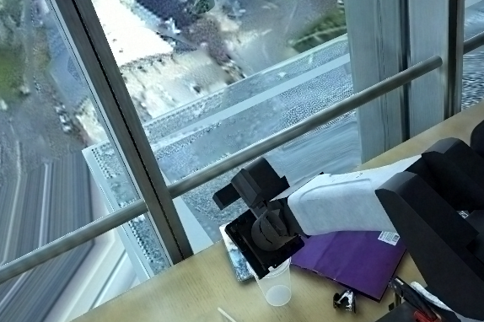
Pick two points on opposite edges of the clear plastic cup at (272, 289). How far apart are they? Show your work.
Real size ~ 6.6 cm
Edge pixels: (262, 292), (290, 284)
Apparent size = sqrt((290 - 262)**2 + (292 - 284)**2) = 29 px
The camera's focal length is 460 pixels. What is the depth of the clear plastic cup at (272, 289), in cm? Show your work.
Distance = focal length * real size / apparent size = 460 * 6.6 / 29 = 104.7 cm
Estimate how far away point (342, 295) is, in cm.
99.3
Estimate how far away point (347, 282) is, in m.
1.02
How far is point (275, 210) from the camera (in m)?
0.58
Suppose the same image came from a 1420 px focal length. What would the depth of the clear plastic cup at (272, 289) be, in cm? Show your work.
Distance = focal length * real size / apparent size = 1420 * 6.6 / 29 = 323.2 cm
